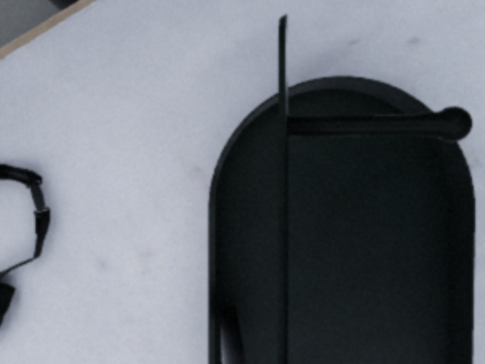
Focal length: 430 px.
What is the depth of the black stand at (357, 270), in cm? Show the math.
True span ~ 16.4 cm
Opposite edges: (208, 270), (473, 270)
Span in the image = 473 - 208 = 265 px
Depth = focal length * true span / span in the image = 430 * 16.4 / 265 = 26.6 cm
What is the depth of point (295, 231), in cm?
28.2
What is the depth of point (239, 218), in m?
0.281
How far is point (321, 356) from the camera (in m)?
0.284
